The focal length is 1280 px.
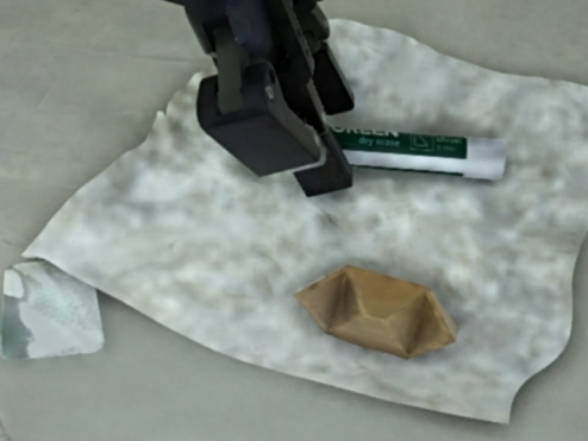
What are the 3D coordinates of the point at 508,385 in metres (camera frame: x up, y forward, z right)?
(-0.064, 0.494, 0.083)

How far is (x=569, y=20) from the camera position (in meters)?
0.645

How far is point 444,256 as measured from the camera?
1.752 ft

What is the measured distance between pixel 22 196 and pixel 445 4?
238mm

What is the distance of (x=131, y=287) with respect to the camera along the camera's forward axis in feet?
1.693

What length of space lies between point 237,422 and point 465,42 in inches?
9.58

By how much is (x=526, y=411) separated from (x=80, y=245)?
0.190 metres

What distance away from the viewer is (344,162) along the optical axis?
0.538 meters

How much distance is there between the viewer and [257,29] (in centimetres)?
46.7

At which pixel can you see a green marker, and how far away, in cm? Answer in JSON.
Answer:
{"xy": [432, 158], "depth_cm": 55.8}

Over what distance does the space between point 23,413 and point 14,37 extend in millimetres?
212

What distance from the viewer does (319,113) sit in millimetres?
508

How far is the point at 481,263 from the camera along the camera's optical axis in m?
0.531

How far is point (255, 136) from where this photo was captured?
46.7 cm

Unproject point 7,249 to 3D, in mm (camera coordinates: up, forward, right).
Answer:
(-12, 533, -120)
